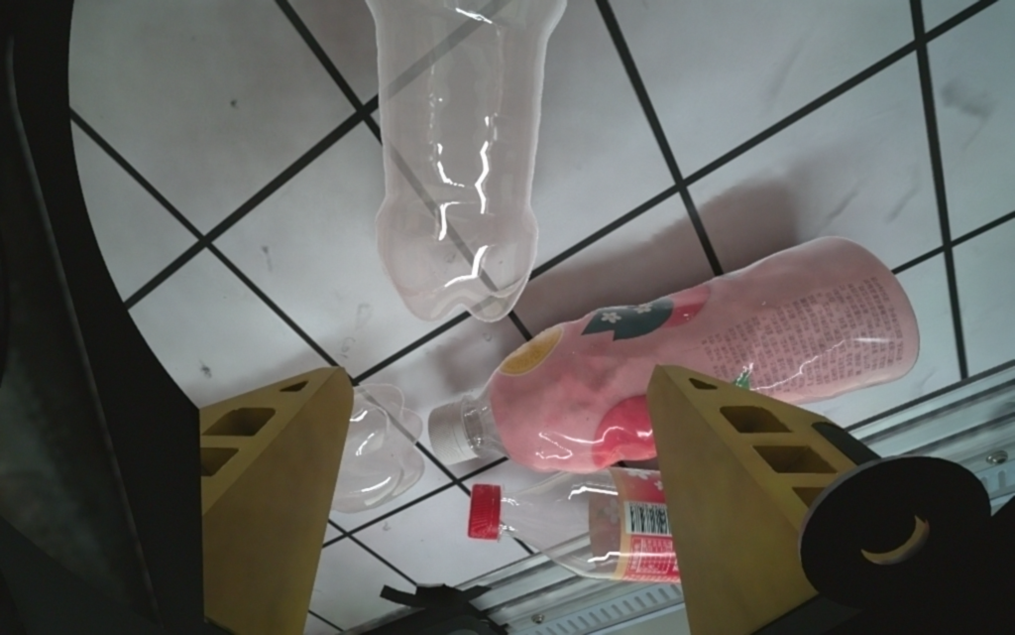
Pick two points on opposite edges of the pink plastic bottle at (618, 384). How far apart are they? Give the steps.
Real size ~ 18.6 cm
Endpoints: (455, 436), (906, 293)
Apparent size = sqrt((906 - 455)**2 + (436 - 293)**2) = 473 px
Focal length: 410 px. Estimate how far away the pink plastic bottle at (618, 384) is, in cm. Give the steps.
Depth = focal length * real size / apparent size = 410 * 18.6 / 473 = 16.1 cm
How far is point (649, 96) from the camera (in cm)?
16.7
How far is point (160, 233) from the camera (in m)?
0.19
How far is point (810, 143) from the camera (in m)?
0.18
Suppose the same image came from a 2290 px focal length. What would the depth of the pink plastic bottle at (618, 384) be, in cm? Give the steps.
Depth = focal length * real size / apparent size = 2290 * 18.6 / 473 = 90.1 cm
